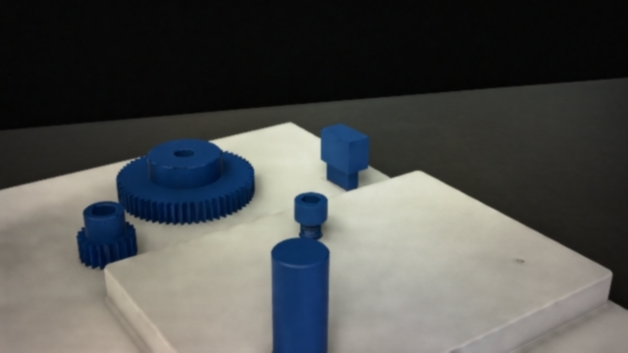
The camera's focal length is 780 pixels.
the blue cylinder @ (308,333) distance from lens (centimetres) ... 22.2
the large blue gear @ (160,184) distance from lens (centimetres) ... 34.5
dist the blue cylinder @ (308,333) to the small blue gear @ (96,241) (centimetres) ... 11.5
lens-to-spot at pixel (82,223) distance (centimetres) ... 33.5
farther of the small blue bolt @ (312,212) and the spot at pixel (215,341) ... small blue bolt @ (312,212)
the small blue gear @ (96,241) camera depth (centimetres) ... 30.0
